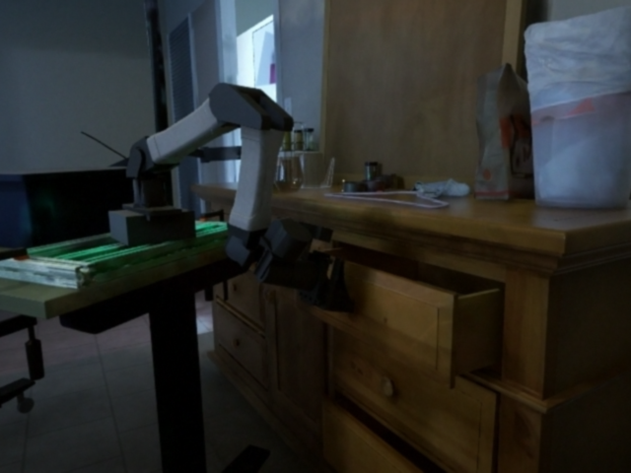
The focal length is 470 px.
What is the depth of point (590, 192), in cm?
84.2
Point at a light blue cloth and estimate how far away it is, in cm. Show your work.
Position in the image: (449, 188)
Opposite edges: (413, 188), (469, 186)
Size in the image = √((469 − 413)² + (188 − 186)²) = 56 px
Physical size ≈ 14.8 cm
Distance = focal length × physical size / size in the image = 470 × 14.8 / 56 = 124.2 cm
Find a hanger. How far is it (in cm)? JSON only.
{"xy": [444, 205], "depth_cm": 92.3}
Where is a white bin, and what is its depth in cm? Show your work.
Position in the image: (604, 92)
Opposite edges: (597, 13), (597, 208)
Size in the image = 208 − 13 = 195 px
Physical size ≈ 32.7 cm
Distance = focal length × physical size / size in the image = 470 × 32.7 / 195 = 78.8 cm
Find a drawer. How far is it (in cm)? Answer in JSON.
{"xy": [248, 342], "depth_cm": 179.7}
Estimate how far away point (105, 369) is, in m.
2.249
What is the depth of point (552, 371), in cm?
73.9
